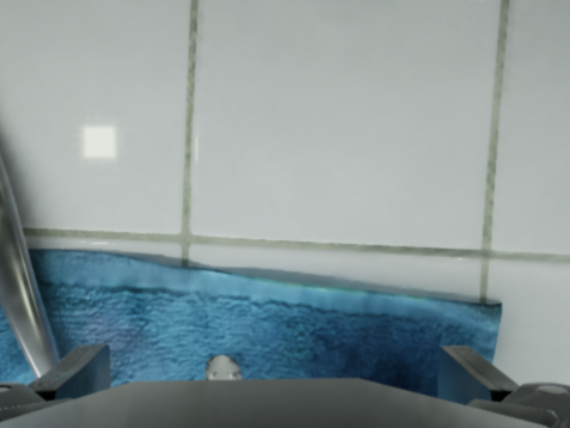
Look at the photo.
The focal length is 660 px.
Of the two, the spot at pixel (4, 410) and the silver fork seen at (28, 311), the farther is the silver fork seen at (28, 311).
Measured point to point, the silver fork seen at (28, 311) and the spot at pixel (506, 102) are 185 millimeters apart.
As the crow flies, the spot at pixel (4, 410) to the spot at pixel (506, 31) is 215 millimeters.
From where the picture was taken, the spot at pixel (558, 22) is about 241 millimeters away.
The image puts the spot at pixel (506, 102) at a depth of 243 millimeters.
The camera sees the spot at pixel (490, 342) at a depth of 246 millimeters.
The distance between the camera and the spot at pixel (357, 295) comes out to 242 millimeters.
